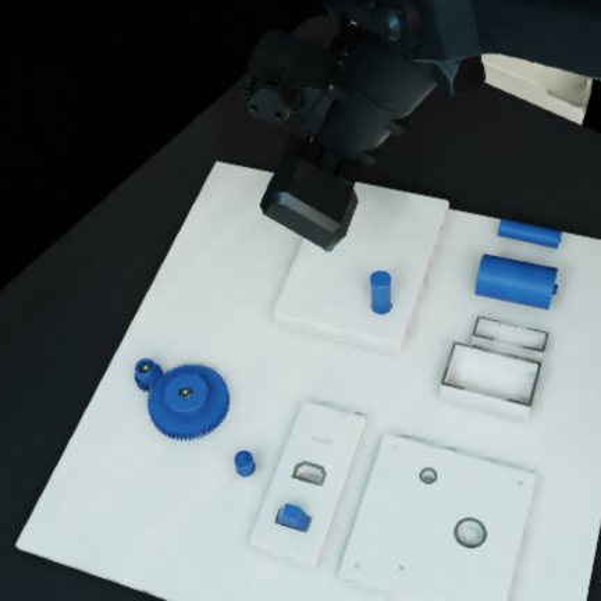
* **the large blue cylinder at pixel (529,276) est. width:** 3.3 cm
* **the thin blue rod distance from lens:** 78.5 cm
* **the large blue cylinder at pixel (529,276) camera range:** 73.6 cm
